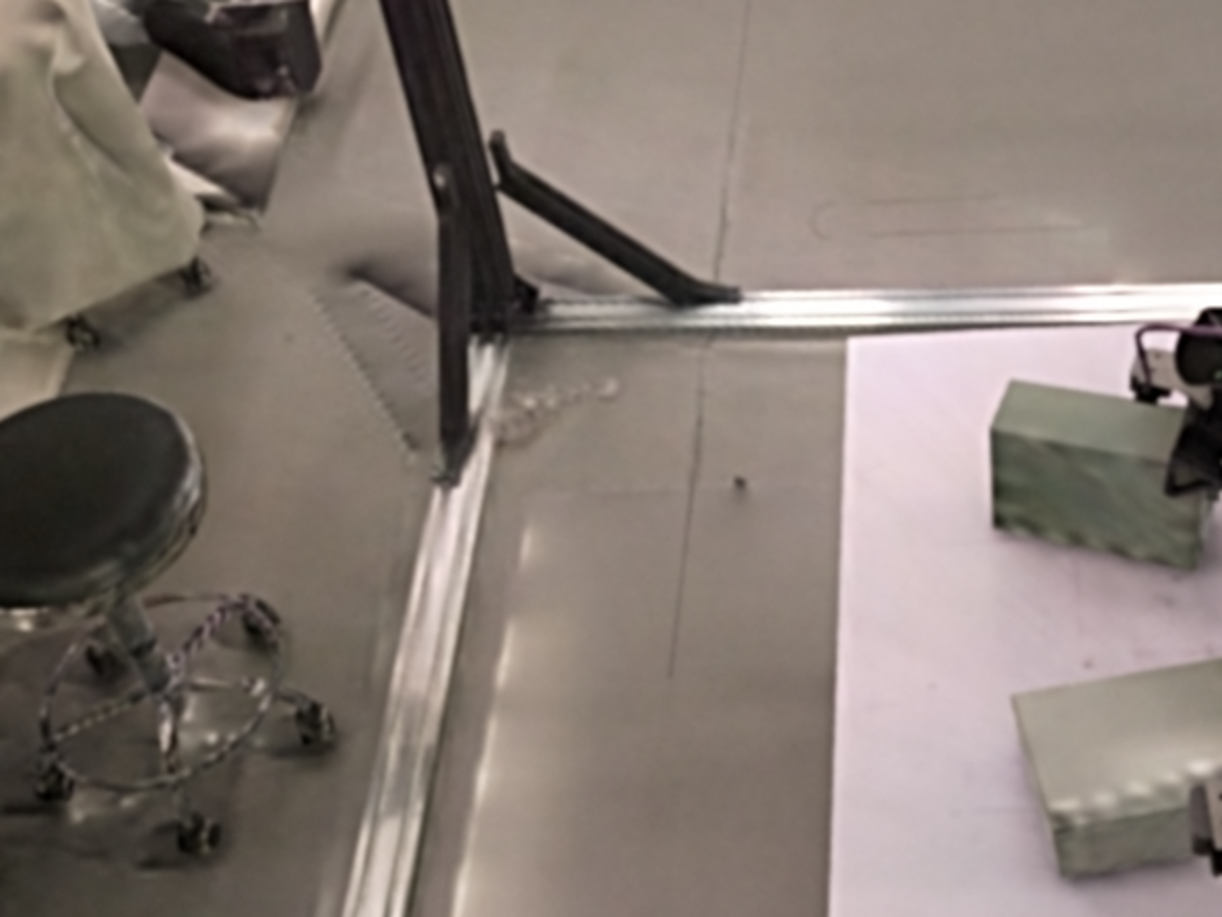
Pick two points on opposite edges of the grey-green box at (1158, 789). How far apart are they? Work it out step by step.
Physical span ≈ 17.0 cm
Edge pixels: (1138, 671), (1171, 859)
Apparent span = √((1171 − 1138)² + (859 − 671)²) = 191 px
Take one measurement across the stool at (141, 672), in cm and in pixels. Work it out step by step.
Physical span ≈ 62.5 cm
Edge pixels: (13, 413), (220, 830)
Apparent span = √((220 − 13)² + (830 − 413)²) = 466 px
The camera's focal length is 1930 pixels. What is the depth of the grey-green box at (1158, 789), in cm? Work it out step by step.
Depth = focal length × physical span / apparent span = 1930 × 17.0 / 191 = 171.8 cm
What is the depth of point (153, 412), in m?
2.443
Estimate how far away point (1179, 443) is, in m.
1.813
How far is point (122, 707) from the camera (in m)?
2.644
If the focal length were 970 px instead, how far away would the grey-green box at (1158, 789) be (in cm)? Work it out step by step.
Depth = focal length × physical span / apparent span = 970 × 17.0 / 191 = 86.3 cm
